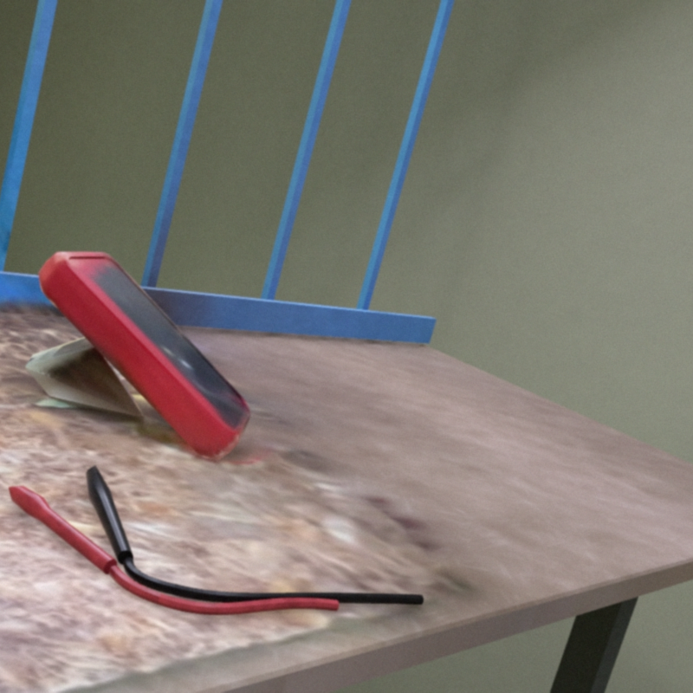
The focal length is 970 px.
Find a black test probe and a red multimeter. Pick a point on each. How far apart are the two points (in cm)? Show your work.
Black test probe: at (108, 507), depth ≈ 55.4 cm
Red multimeter: at (191, 382), depth ≈ 72.4 cm
Gap across the image ≈ 7.8 cm
Depth gap = 72.4 − 55.4 = 17.0 cm
Distance = √(gap across the image² + depth gap²) = √(7.8² + 17.0²) = 18.7 cm
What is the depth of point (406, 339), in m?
1.527
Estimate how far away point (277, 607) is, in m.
0.500
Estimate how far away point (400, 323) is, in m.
1.503
